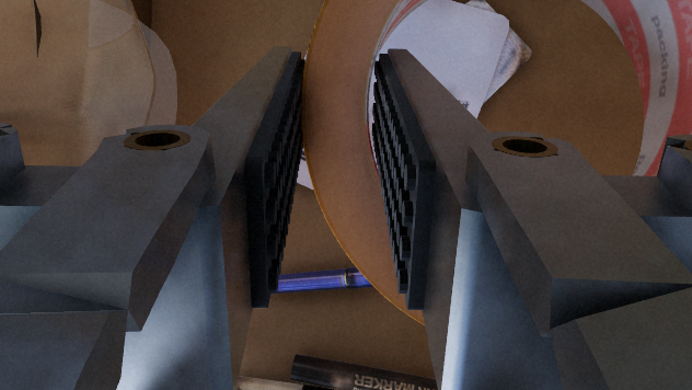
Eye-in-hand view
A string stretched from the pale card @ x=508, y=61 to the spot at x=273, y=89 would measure 10.4 in.
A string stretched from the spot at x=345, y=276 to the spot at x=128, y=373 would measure 10.6 in.
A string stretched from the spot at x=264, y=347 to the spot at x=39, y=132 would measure 6.5 in.
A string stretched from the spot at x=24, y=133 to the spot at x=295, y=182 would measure 8.6 in.
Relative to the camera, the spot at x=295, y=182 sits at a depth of 4.1 in.
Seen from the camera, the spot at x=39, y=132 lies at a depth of 10.6 in.
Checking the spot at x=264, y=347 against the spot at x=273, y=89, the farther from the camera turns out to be the spot at x=264, y=347.
